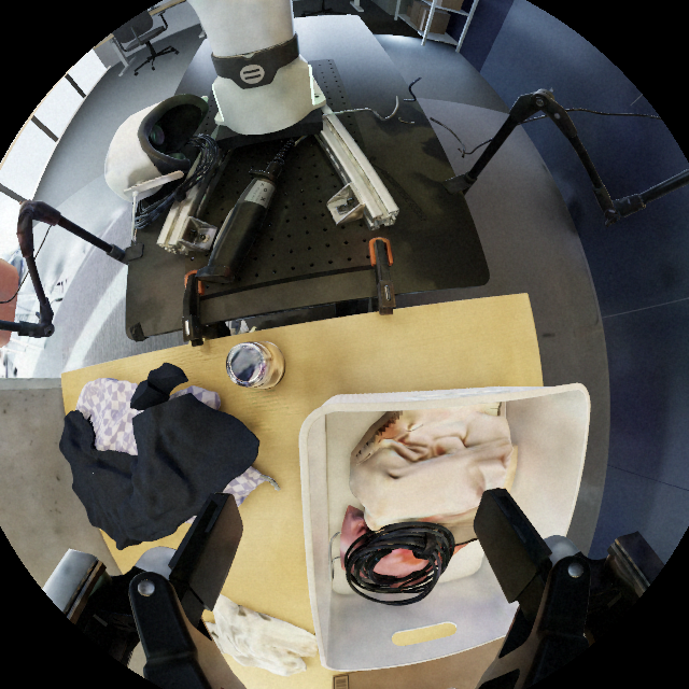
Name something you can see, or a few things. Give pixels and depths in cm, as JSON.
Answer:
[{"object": "white curved shell", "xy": [142, 143], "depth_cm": 21.0}, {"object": "pink garment", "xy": [350, 533], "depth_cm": 29.8}, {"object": "black cylinder", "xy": [243, 228], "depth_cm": 31.2}, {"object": "black shirt", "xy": [214, 445], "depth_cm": 27.4}, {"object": "steel cup", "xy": [265, 374], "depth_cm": 28.0}]

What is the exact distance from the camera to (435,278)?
0.364 m

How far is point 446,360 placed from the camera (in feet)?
1.163

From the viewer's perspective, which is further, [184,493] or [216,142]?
[216,142]

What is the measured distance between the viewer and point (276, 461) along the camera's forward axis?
0.337 metres

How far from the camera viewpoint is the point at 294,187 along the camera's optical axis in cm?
35.6

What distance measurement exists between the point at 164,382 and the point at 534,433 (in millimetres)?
464

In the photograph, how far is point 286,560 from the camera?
0.323 m

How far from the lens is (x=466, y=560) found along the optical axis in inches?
12.74

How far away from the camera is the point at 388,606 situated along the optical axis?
28.0cm

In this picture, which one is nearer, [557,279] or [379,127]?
[379,127]

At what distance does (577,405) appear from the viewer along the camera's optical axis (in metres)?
0.206

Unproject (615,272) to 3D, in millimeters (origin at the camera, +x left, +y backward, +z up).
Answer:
(-1670, -1005, 442)

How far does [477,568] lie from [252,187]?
0.728m

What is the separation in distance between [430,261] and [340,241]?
133 mm

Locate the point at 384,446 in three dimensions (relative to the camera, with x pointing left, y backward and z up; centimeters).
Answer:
(-5.0, -31.2, -12.5)

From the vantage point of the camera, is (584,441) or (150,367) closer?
(584,441)

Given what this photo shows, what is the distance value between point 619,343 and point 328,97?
6.433 ft
